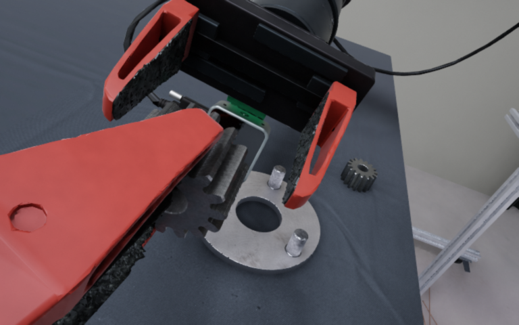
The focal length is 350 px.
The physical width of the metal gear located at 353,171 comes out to 0.042 m.
